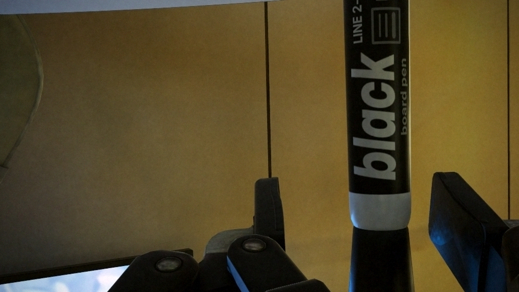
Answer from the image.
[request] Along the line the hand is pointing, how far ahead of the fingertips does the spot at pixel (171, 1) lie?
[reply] 14.1cm.
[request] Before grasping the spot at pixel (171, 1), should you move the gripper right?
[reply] no
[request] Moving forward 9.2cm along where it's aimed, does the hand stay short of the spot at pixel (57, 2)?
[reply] yes
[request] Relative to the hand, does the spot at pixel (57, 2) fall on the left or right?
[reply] It's left for the spot at pixel (57, 2).
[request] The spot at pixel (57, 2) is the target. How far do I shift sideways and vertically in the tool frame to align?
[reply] You'd move 12.5cm left and 4.5cm up.
